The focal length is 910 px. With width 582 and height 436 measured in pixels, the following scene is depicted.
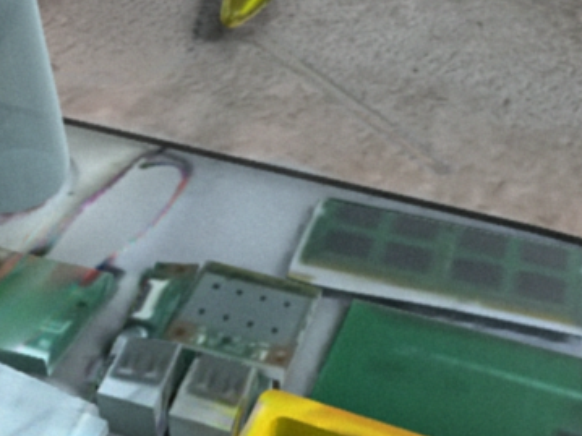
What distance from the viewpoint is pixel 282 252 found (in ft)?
0.771

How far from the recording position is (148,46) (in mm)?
303

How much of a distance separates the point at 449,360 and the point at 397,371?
1.2 cm

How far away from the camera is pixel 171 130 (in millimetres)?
267

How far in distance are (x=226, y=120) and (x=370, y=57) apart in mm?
59

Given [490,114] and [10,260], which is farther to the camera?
[490,114]

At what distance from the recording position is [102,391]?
7.24 inches

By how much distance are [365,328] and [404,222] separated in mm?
39

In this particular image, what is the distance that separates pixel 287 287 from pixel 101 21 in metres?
0.143

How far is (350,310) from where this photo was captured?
21.6 cm

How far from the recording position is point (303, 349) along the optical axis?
0.693 feet

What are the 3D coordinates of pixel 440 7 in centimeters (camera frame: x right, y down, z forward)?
(5.3, -7.5, 32.6)

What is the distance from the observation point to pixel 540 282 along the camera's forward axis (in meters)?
0.225

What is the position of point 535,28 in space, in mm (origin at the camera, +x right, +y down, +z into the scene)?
(83, -65, 316)

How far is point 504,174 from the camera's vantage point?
256 mm
